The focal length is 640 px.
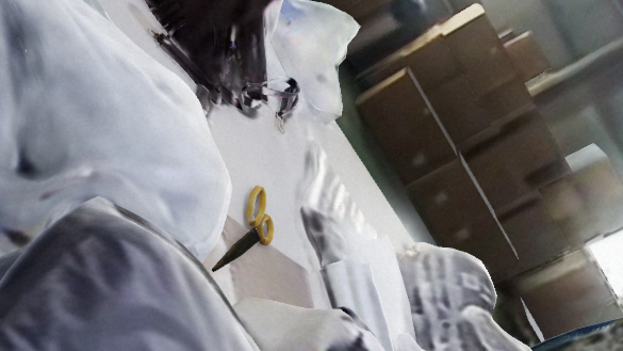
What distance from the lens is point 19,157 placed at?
1.492 feet

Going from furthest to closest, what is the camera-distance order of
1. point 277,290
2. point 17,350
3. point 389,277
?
point 389,277
point 277,290
point 17,350

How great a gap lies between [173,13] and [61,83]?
540mm

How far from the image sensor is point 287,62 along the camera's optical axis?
1475mm

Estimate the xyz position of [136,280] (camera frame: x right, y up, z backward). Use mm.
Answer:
(-81, -48, -295)

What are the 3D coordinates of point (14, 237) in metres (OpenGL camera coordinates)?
(-0.178, -0.037, -0.381)

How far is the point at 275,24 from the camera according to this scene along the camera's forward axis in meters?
1.110

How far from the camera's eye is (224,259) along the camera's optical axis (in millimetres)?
733

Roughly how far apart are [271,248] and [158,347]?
598mm

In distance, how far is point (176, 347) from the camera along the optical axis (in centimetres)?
29.0

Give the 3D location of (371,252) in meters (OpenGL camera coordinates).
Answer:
(0.116, -0.150, -1.249)

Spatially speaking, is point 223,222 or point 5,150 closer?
point 5,150

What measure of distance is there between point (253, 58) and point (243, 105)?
82 mm

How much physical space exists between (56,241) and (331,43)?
1252mm

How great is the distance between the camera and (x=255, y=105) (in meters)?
1.111

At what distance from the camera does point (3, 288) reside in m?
0.255

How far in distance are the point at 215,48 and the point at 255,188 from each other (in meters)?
0.219

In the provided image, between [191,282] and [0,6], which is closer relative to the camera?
[191,282]

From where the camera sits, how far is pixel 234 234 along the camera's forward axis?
801 millimetres

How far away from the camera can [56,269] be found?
0.271 m

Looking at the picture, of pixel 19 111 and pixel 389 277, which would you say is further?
pixel 389 277

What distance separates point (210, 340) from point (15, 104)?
0.233 meters

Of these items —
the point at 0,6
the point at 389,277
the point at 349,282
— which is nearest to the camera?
the point at 0,6
